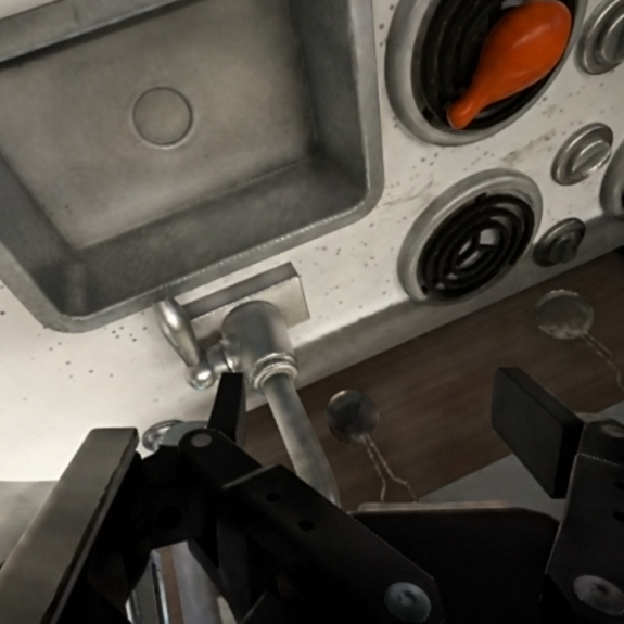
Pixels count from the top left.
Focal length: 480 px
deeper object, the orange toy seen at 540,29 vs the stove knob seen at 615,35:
The stove knob
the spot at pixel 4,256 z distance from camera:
26.8 centimetres
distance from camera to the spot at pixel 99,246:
35.4 centimetres
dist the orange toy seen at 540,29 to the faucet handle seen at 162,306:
26.7 centimetres
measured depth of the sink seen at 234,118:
33.6 centimetres
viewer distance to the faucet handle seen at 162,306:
30.6 centimetres
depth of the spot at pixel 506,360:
46.2 centimetres
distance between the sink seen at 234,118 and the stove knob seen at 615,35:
25.8 centimetres
